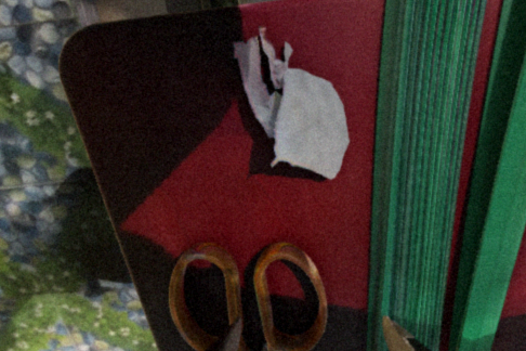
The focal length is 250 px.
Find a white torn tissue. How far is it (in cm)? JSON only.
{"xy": [301, 139], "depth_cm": 13.0}
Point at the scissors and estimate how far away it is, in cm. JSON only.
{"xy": [272, 349], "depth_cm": 17.5}
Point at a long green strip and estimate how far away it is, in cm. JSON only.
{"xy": [500, 257], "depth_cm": 16.1}
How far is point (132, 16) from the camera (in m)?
0.576
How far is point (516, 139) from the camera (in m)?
0.139
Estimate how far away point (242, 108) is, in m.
0.139
